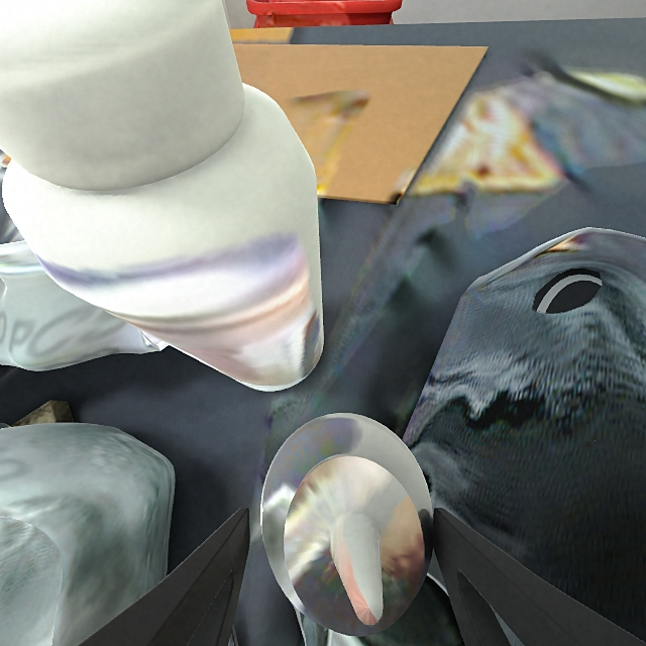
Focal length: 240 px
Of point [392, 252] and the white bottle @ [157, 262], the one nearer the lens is the white bottle @ [157, 262].
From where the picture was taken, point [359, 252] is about 267 mm away.
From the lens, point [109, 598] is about 112 mm away.
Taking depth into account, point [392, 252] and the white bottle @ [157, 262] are 249 mm apart.
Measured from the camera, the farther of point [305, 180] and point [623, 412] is point [623, 412].
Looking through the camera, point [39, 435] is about 132 mm away.
